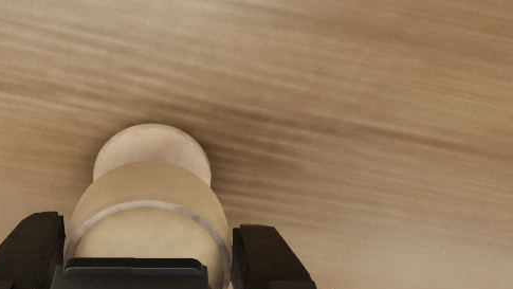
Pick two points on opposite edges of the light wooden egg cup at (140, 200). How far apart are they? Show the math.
True span ≈ 4.1 cm
Edges: (87, 187), (227, 223)
Span in pixels = √((227 − 87)² + (223 − 187)²) = 145 px
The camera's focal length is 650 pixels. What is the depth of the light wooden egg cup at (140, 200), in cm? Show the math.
Distance from the camera = focal length × true span ÷ span in pixels = 650 × 4.1 ÷ 145 = 18.4 cm
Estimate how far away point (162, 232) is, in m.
0.165
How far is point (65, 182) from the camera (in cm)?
23.4
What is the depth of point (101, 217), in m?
0.173
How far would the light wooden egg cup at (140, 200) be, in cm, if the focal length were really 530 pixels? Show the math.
Distance from the camera = focal length × true span ÷ span in pixels = 530 × 4.1 ÷ 145 = 15.0 cm
